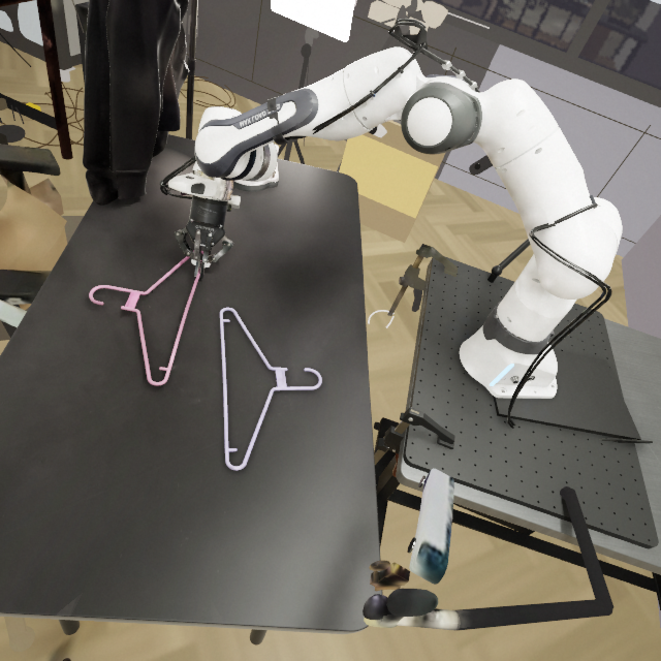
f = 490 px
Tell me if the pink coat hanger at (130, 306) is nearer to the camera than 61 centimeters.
No.

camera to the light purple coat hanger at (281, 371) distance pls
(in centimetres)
100.4 centimeters.

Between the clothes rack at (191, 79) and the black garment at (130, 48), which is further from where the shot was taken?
The clothes rack.

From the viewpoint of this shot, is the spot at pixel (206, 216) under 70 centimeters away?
No.

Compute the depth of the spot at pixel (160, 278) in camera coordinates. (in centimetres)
110.5 centimeters.

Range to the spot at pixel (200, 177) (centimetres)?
100.6 centimeters.

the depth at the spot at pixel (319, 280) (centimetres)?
123.0 centimeters.

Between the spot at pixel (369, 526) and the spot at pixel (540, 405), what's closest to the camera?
The spot at pixel (369, 526).

